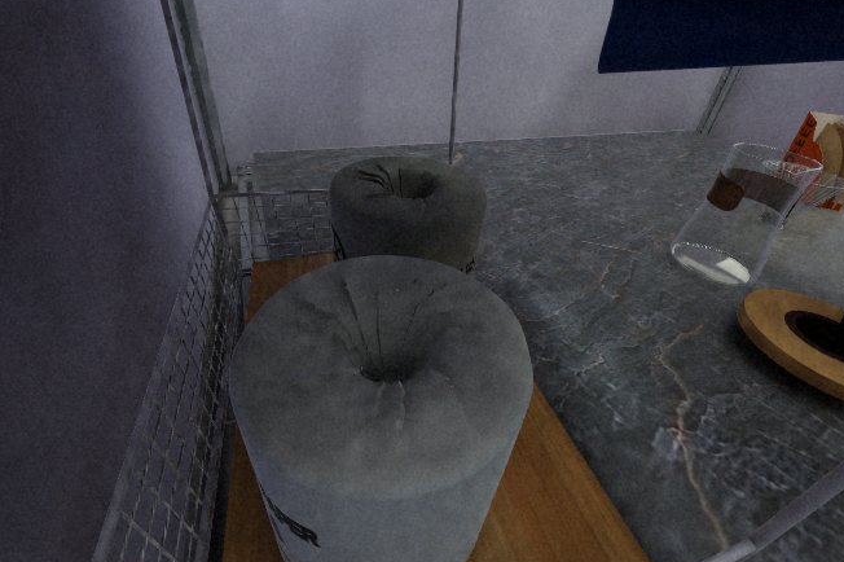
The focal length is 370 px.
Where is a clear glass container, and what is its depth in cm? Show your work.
Location: (746, 219)
Edges: (704, 278), (780, 149)
Span in pixels = sqrt((780 - 704)**2 + (278 - 149)**2) = 150 px
Actual span ~ 15.3 cm
Distance = focal length * actual span / span in pixels = 370 * 15.3 / 150 = 37.7 cm
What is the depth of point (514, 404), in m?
0.115
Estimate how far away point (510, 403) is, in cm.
11.5
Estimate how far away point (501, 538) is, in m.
0.177
